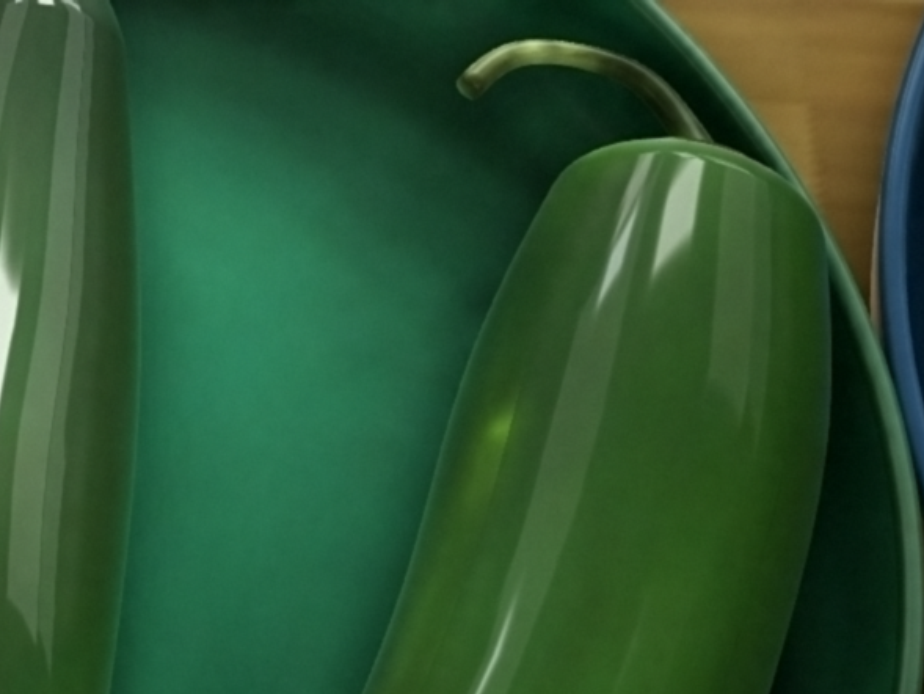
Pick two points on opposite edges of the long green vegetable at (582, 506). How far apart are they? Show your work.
Actual size ≈ 3.7 cm
Edge pixels: (434, 474), (806, 556)
Size in pixels = √((806 - 434)² + (556 - 474)²) = 381 px
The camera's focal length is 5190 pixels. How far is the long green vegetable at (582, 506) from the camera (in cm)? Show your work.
Distance from the camera = focal length × actual size / size in pixels = 5190 × 3.7 / 381 = 50.4 cm
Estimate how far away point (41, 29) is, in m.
0.52
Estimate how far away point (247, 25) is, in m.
0.55
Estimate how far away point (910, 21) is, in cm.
57.4
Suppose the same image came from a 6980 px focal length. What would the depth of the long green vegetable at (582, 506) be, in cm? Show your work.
Distance from the camera = focal length × actual size / size in pixels = 6980 × 3.7 / 381 = 67.8 cm
